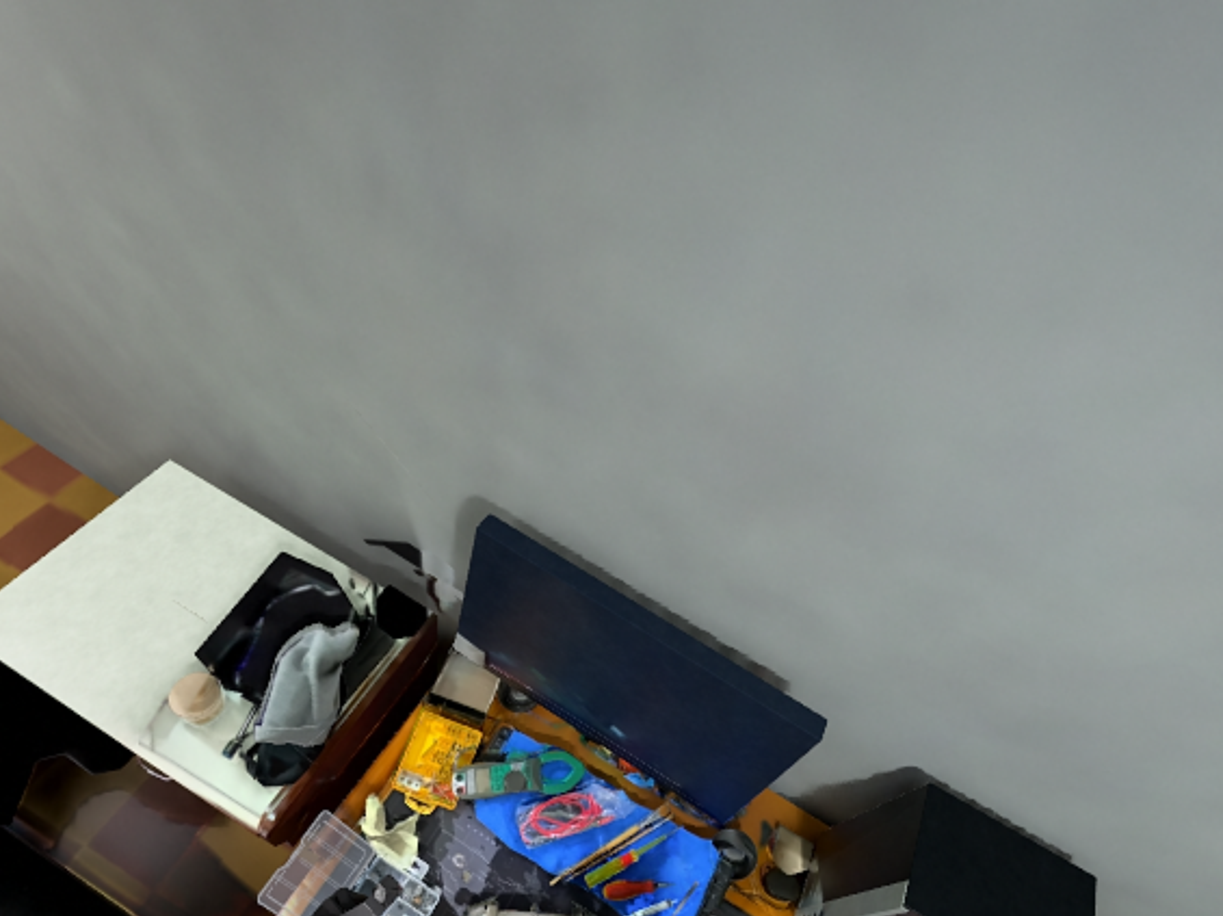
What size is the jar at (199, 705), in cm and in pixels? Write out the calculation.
Real span ≈ 8.2 cm
Edges: (185, 676), (208, 722)
Span in pixels = √((208 - 185)² + (722 - 676)²) = 51 px
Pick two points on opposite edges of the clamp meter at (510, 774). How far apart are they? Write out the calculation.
Real span ≈ 20.9 cm
Edges: (452, 778), (584, 770)
Span in pixels = √((584 - 452)² + (778 - 770)²) = 132 px
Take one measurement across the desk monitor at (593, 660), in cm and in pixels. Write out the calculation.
Real span ≈ 51.6 cm
Edges: (465, 582), (779, 775)
Span in pixels = √((779 - 465)² + (775 - 582)²) = 369 px
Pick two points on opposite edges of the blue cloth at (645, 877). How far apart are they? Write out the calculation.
Real span ≈ 15.8 cm
Edges: (619, 913), (683, 827)
Span in pixels = √((683 - 619)² + (913 - 827)²) = 107 px
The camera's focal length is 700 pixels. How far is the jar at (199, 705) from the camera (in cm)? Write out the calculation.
Depth = focal length · real span / span in pixels = 700 · 8.2 / 51 = 112.5 cm
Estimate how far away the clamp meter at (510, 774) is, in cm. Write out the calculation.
Depth = focal length · real span / span in pixels = 700 · 20.9 / 132 = 110.8 cm
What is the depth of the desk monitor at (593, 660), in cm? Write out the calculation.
Depth = focal length · real span / span in pixels = 700 · 51.6 / 369 = 97.9 cm
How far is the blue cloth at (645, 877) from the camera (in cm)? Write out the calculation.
Depth = focal length · real span / span in pixels = 700 · 15.8 / 107 = 103.4 cm
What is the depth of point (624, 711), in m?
1.040
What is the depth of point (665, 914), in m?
1.064
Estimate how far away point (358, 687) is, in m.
1.181
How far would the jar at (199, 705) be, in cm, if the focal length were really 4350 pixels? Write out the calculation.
Depth = focal length · real span / span in pixels = 4350 · 8.2 / 51 = 699.4 cm
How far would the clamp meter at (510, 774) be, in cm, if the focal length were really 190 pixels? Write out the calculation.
Depth = focal length · real span / span in pixels = 190 · 20.9 / 132 = 30.1 cm
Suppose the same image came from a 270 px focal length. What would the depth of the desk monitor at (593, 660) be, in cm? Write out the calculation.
Depth = focal length · real span / span in pixels = 270 · 51.6 / 369 = 37.8 cm
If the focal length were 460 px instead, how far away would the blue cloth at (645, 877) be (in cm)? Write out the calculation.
Depth = focal length · real span / span in pixels = 460 · 15.8 / 107 = 67.9 cm
